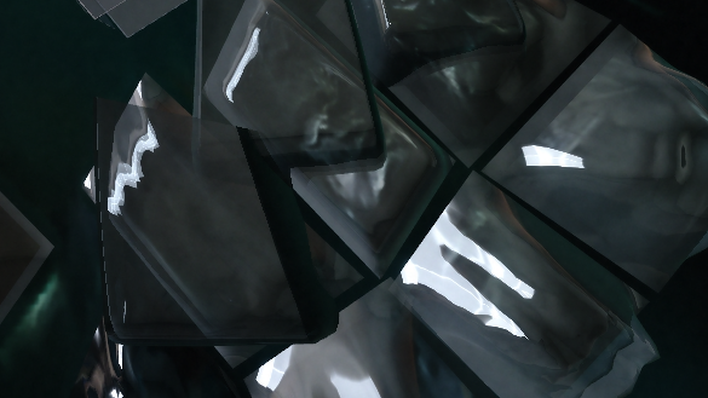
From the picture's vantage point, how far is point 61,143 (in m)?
0.600

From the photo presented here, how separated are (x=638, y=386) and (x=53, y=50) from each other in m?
1.024

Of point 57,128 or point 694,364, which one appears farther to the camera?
point 694,364

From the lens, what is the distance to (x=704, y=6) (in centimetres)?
67.7

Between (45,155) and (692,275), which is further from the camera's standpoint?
(692,275)

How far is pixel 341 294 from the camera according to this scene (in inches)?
26.29

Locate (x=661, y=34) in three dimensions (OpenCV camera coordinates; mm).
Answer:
(468, -250, 674)

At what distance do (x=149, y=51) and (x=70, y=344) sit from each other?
0.422 meters

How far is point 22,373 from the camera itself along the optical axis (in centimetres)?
63.0

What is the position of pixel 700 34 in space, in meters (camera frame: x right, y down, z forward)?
(0.533, -0.253, 0.681)

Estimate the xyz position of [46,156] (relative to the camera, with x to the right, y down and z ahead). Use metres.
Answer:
(-0.407, -0.056, 0.600)

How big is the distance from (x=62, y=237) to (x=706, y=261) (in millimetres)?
993

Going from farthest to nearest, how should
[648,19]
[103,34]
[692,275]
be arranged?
[692,275] > [648,19] > [103,34]

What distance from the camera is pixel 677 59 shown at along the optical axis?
2.238ft

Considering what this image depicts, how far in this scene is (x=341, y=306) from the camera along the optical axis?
0.670 m

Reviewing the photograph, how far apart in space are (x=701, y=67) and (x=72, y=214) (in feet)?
3.130

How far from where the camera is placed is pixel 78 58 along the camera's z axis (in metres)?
0.590

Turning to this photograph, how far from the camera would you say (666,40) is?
676 millimetres

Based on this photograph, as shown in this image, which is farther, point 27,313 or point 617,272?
point 617,272

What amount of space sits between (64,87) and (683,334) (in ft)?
3.349

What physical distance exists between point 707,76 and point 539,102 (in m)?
0.280

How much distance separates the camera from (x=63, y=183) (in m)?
0.606

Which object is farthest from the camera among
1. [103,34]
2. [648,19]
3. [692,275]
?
[692,275]
